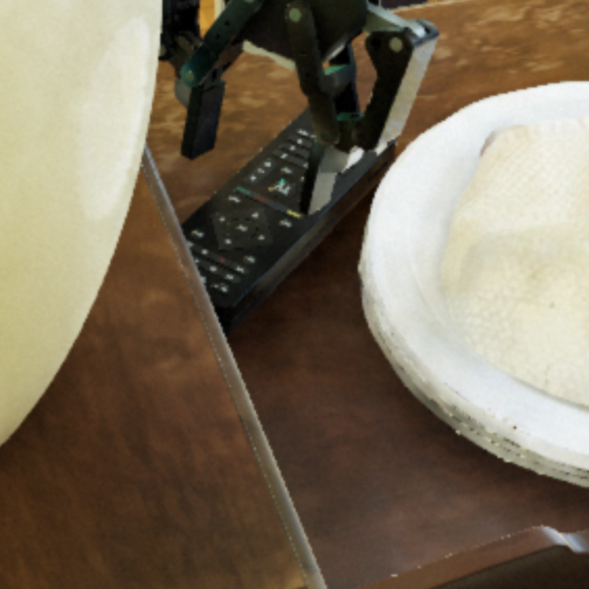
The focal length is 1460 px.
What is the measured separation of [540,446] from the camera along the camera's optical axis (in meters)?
0.627

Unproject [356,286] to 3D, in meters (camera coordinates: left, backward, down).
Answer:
(-0.031, -0.736, -0.004)

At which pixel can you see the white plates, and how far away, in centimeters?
(583,481), 63.0 centimeters

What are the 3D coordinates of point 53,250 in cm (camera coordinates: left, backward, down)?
(6.7, -39.9, -1.2)

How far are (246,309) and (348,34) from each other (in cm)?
14.0

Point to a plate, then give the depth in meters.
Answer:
(556, 450), 0.625 meters

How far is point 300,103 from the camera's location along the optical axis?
2.754ft

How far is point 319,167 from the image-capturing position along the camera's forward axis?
2.256ft

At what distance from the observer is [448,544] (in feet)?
2.056

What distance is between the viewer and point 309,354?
2.302ft

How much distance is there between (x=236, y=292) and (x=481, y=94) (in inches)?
9.33

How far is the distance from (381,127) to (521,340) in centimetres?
11.3

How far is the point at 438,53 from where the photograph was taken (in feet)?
2.877

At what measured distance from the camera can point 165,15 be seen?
0.698 meters

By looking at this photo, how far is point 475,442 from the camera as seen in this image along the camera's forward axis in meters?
0.643
